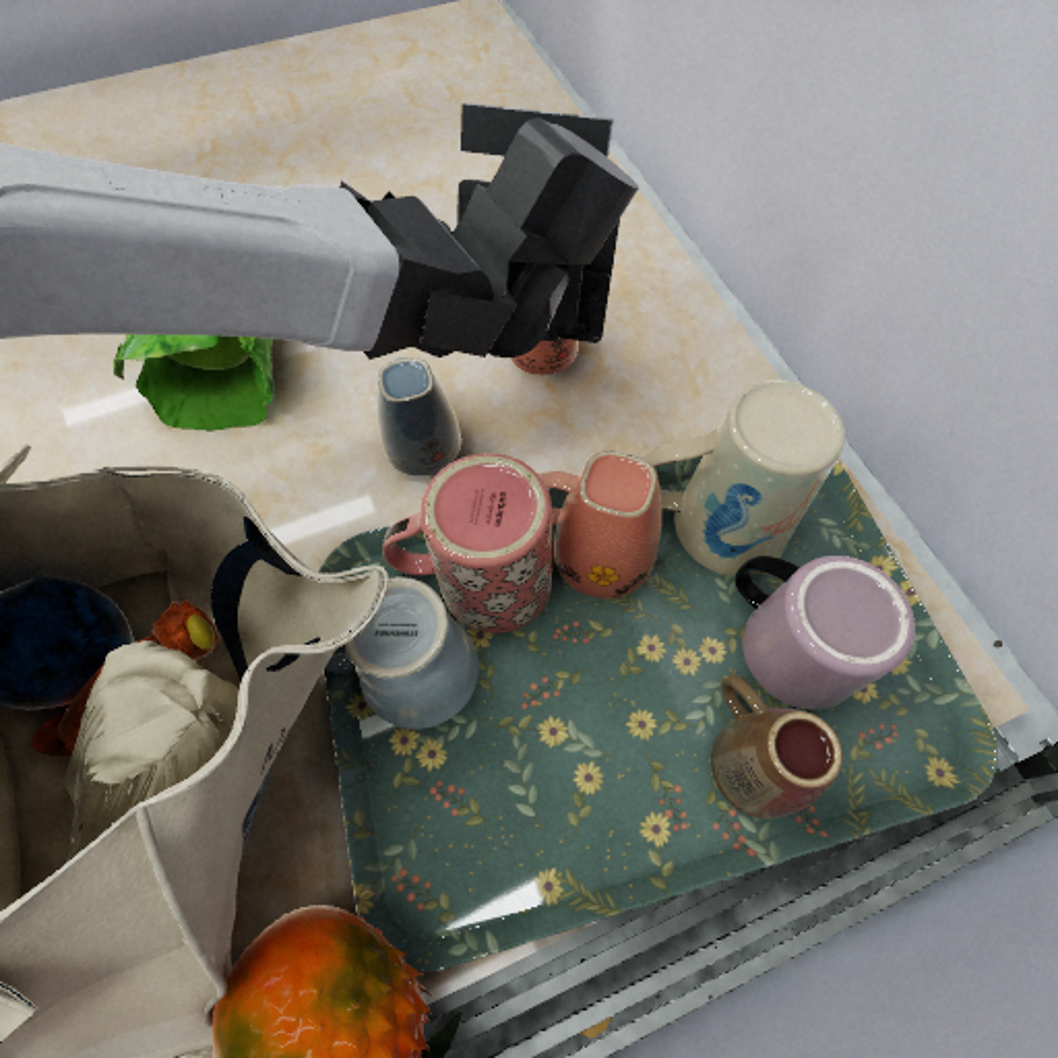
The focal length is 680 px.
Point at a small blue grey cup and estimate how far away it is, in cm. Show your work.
Location: (412, 426)
Edge pixels: (394, 357), (433, 472)
Span in pixels = sqrt((433 - 394)^2 + (472 - 357)^2) = 121 px
Real span: about 10.2 cm
Distance from the camera = focal length * real span / span in pixels = 680 * 10.2 / 121 = 57.3 cm
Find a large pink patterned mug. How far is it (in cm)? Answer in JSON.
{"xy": [476, 534], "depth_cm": 43.2}
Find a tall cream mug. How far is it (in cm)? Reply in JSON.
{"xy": [755, 486], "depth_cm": 44.6}
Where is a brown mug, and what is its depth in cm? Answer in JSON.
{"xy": [790, 761], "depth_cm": 39.9}
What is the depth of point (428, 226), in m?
0.35
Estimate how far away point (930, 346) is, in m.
0.51
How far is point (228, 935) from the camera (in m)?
0.34
